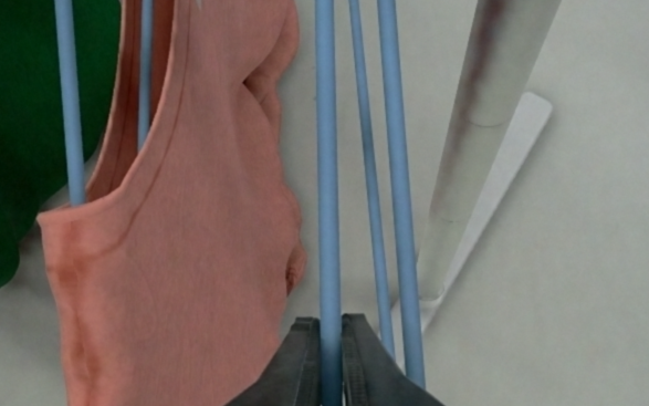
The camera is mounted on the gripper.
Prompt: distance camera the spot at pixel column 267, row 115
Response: About 59.4 cm.

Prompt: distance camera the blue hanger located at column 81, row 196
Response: About 19.3 cm.

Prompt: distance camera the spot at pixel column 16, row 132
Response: About 46.5 cm.

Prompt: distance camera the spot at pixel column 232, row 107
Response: About 53.9 cm.

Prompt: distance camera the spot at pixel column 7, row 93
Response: About 46.1 cm.

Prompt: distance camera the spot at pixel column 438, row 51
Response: About 61.9 cm.

